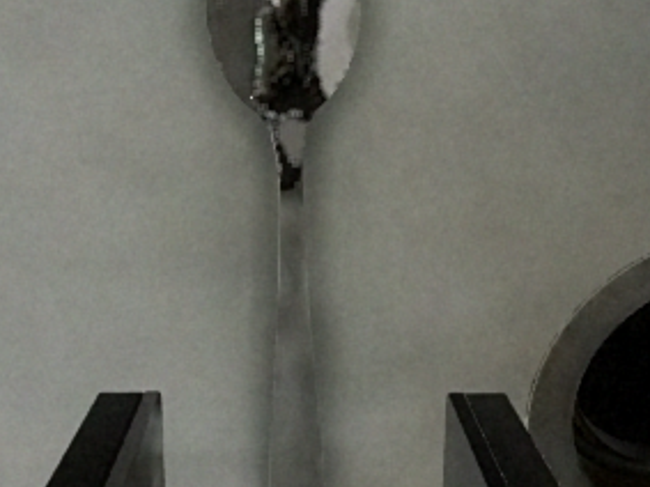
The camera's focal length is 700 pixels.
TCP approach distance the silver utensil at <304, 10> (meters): 0.094
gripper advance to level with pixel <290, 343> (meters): 0.090
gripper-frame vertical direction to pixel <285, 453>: down
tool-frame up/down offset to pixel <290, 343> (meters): 0.025 down
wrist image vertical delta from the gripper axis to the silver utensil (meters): 0.058 up
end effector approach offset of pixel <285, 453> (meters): 0.096
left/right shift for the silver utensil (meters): 0.003 right
